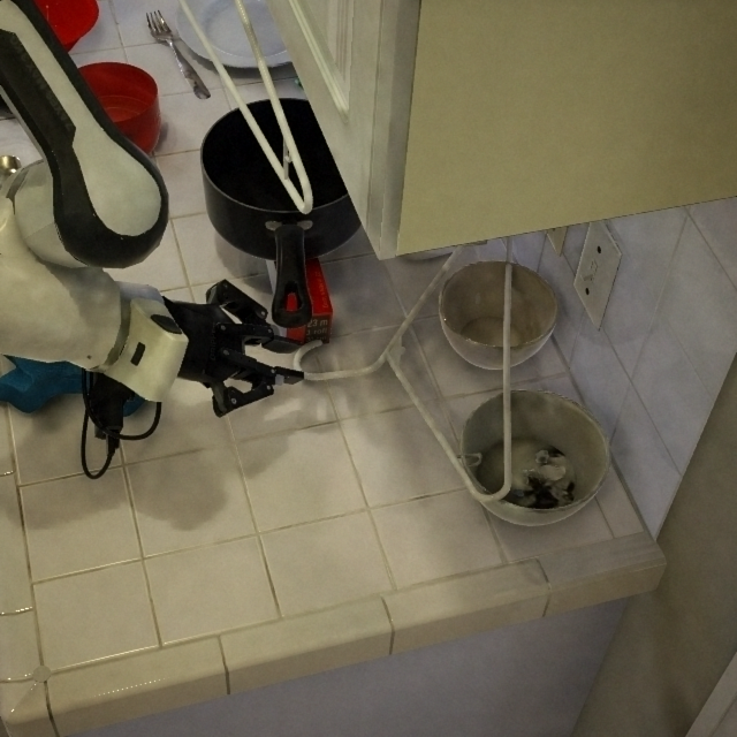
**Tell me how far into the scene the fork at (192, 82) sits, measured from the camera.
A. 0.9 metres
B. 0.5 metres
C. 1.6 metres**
C

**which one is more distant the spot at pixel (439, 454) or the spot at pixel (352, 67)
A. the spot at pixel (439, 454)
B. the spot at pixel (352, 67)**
A

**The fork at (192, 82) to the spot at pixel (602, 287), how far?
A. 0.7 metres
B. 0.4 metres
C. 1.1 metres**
A

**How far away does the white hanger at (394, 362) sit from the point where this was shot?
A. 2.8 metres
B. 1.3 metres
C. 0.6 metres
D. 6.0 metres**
B

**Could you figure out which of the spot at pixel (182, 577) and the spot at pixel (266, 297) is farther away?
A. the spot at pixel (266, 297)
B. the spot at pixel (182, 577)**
A

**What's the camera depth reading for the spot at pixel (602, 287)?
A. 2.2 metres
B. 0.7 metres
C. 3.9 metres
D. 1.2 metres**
D

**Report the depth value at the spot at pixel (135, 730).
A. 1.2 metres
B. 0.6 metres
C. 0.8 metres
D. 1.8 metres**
A

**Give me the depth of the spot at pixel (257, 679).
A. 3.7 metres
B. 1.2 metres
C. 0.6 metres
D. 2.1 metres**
B

